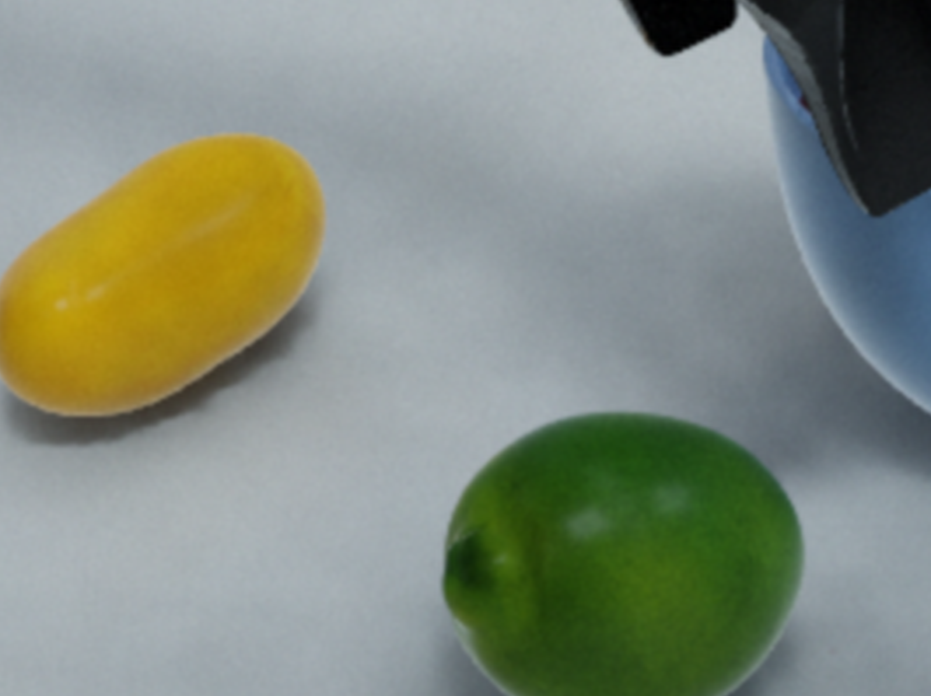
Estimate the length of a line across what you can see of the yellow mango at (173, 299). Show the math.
True size ≈ 5.3 cm
Endpoints: (102, 192), (216, 363)
Apparent size = √((216 − 102)² + (363 − 192)²) = 206 px
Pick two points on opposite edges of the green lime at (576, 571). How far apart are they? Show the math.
True size ≈ 8.0 cm
Endpoints: (444, 571), (805, 571)
Apparent size = 805 − 444 = 361 px
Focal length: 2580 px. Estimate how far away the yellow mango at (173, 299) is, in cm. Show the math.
Depth = focal length × true size / apparent size = 2580 × 5.3 / 206 = 66.4 cm
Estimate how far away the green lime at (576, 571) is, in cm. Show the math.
Depth = focal length × true size / apparent size = 2580 × 8.0 / 361 = 57.2 cm
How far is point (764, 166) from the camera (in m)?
0.827
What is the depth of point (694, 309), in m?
0.739
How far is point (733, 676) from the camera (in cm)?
54.9
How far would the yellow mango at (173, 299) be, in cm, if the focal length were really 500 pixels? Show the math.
Depth = focal length × true size / apparent size = 500 × 5.3 / 206 = 12.9 cm
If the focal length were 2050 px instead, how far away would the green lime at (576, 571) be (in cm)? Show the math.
Depth = focal length × true size / apparent size = 2050 × 8.0 / 361 = 45.4 cm
